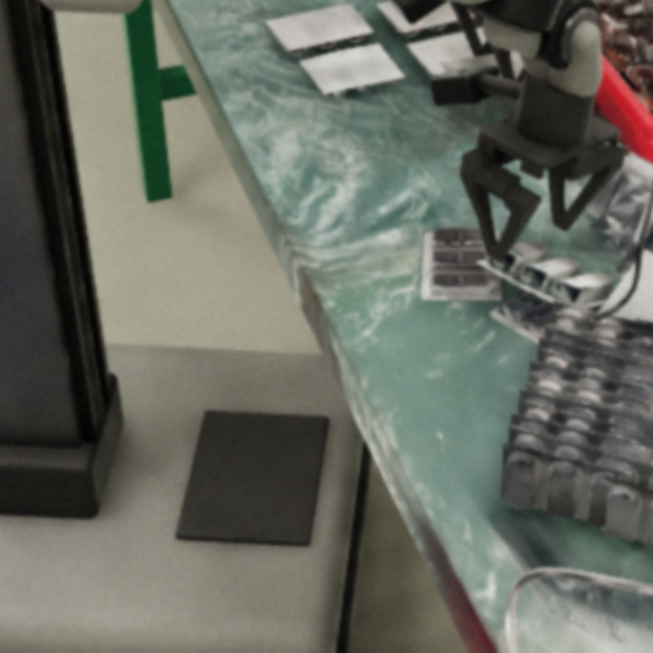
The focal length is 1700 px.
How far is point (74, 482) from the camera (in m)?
1.856
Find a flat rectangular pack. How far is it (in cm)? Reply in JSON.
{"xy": [299, 35], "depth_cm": 161.3}
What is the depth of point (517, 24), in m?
1.158
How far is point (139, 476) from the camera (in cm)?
195.0
